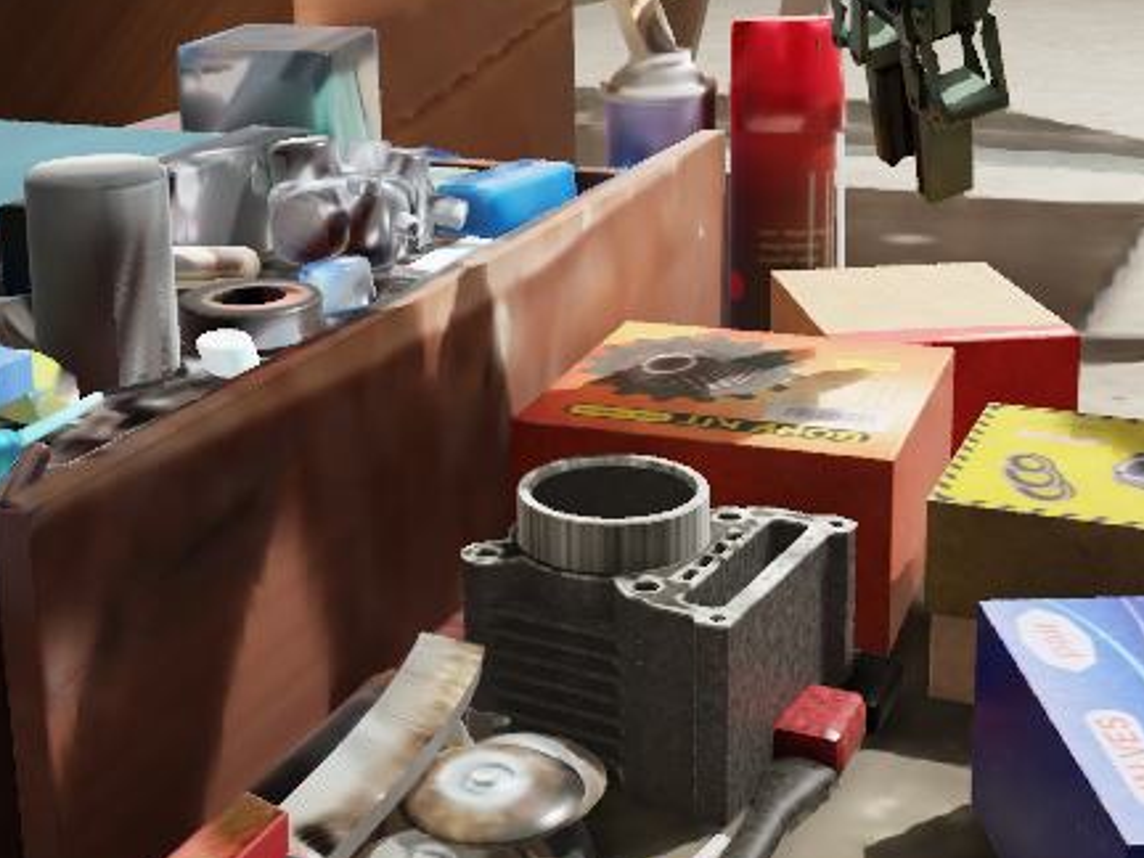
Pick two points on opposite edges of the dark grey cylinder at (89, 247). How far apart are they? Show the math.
Real size ≈ 8.9 cm
Endpoints: (24, 184), (177, 333)
Size in the image = √((177 − 24)² + (333 − 184)²) = 214 px
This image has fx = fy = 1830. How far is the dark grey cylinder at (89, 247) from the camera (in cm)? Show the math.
Depth = focal length × real size ÷ size in the image = 1830 × 8.9 ÷ 214 = 76.1 cm
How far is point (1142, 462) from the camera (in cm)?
72.0
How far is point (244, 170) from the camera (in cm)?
97.6
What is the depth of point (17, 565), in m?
0.52
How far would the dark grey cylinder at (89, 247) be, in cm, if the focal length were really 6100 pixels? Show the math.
Depth = focal length × real size ÷ size in the image = 6100 × 8.9 ÷ 214 = 253.7 cm
